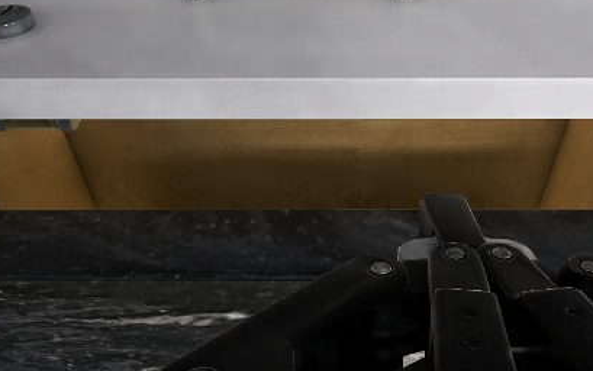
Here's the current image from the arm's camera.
Question: How far into the scene is point (161, 318), counting from the camera (centimetres)? A rough figure will do. Digits only.
Answer: 23

Question: I want the one farther from the camera, point (73, 157) or point (387, 89).
Answer: point (73, 157)

Question: How much farther than point (308, 329) is point (42, 367) from the camera (centimetres)? A rough figure will do. Digits only.
Answer: 16

Question: Which is nearest the camera out of point (216, 58) and point (471, 192)?
Answer: point (216, 58)

Question: Q: distance between point (216, 58) and point (387, 89) (centimetres)? A rough figure will do. Digits only.
Answer: 7

Question: How far from point (161, 318) is point (73, 157) (centimetres)? A rough figure will do. Digits only.
Answer: 19

